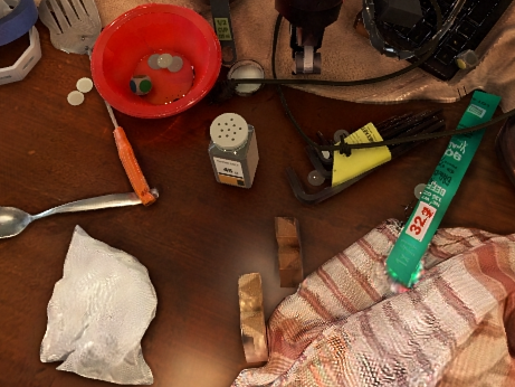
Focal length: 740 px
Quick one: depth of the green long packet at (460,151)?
81.7 cm.
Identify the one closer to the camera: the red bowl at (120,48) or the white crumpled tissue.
The white crumpled tissue.
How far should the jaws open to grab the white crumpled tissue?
11.2 cm.
